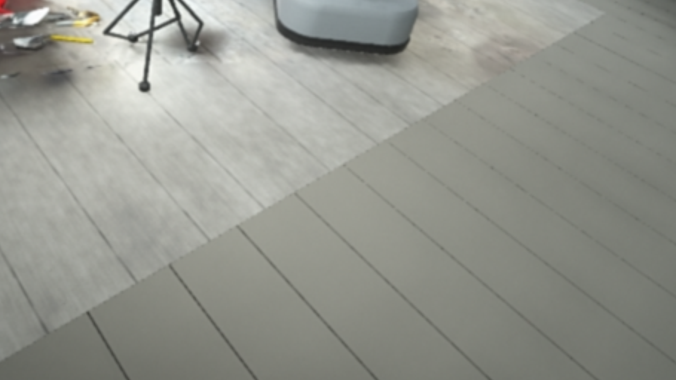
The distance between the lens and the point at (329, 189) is 1.63 m.
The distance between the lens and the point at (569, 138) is 2.13 m.
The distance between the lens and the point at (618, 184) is 2.00 m.
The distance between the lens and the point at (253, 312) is 1.29 m.
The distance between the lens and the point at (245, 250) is 1.40 m.
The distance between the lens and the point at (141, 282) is 1.25 m.
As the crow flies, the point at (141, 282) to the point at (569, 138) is 1.68 m.
